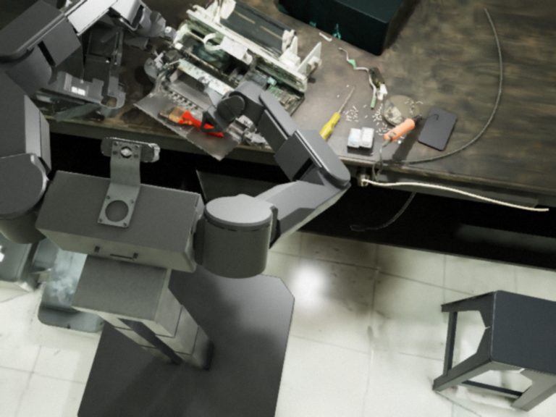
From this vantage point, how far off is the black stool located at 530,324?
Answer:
About 1.6 meters.
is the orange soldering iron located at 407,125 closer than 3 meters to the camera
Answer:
Yes.
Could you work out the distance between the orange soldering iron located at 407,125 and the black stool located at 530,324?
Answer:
About 0.7 meters.
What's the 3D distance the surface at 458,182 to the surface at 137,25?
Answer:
About 0.9 meters.
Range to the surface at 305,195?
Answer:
About 1.1 meters.
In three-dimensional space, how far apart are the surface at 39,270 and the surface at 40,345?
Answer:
About 0.3 meters.
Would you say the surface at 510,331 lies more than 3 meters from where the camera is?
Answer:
No.
